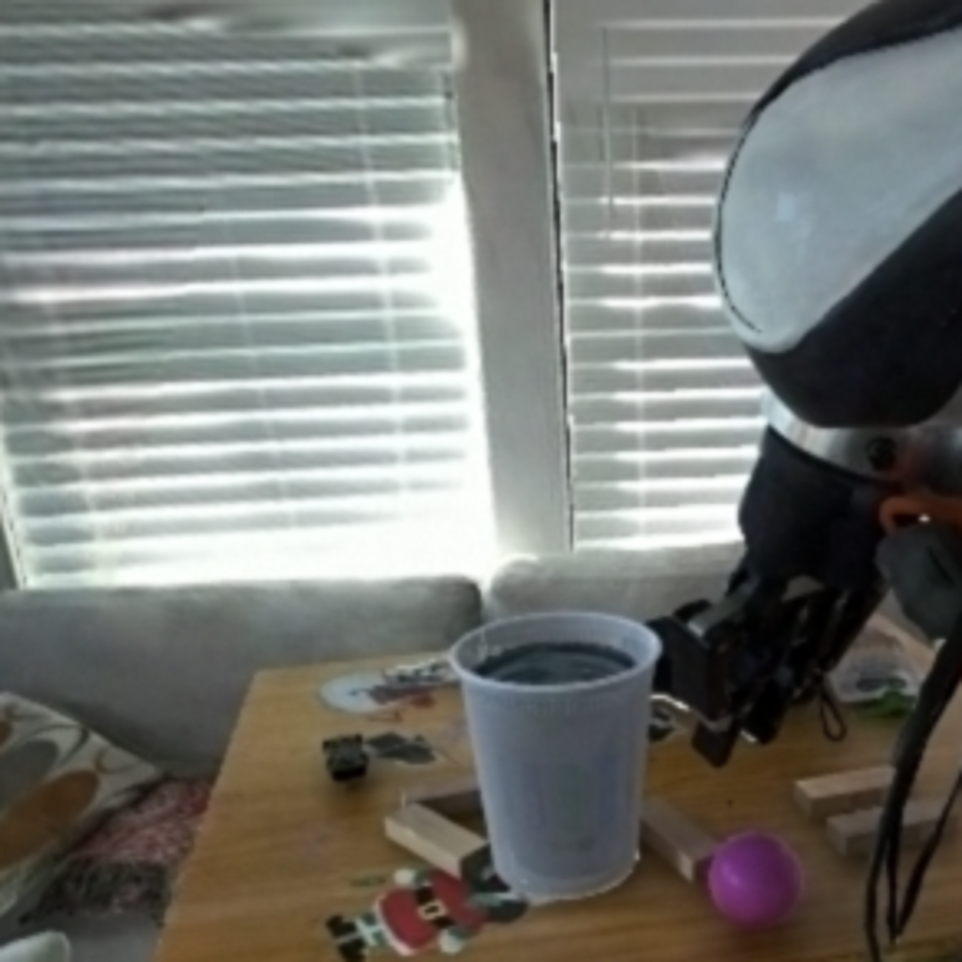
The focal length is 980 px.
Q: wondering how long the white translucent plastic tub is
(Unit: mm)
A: Approximately 169 millimeters
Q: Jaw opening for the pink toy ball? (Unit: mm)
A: Approximately 48 millimeters
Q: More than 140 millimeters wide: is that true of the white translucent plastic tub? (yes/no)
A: No
